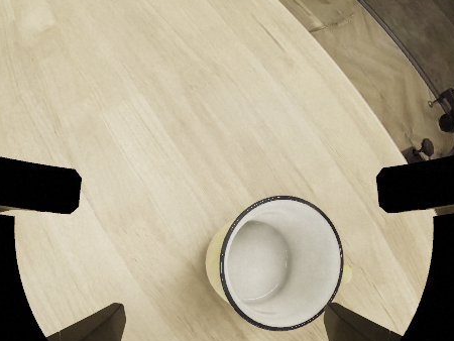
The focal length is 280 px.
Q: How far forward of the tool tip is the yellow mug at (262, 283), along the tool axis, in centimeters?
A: 13.4 cm ahead.
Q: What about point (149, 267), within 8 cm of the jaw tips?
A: nope
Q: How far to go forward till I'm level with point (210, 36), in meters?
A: About 0.254 m.
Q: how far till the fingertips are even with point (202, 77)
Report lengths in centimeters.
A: 22.4 cm ahead.
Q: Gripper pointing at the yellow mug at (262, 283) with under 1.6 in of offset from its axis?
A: nope
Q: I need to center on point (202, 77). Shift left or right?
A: Left, as far as I can tell.
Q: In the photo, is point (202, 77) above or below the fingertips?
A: In the photo, point (202, 77) is above the fingertips.
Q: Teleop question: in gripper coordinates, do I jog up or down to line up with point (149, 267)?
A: In the gripper frame, the vertical direction toward point (149, 267) is down.
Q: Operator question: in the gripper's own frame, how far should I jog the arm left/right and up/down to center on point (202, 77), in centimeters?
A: To line the gripper up with point (202, 77) in its own frame, it should move 2.5 cm left and 13.9 cm up.
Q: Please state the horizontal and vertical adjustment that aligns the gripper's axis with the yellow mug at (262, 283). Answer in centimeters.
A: It's 3.6 cm right and 6.3 cm down in the gripper's frame.
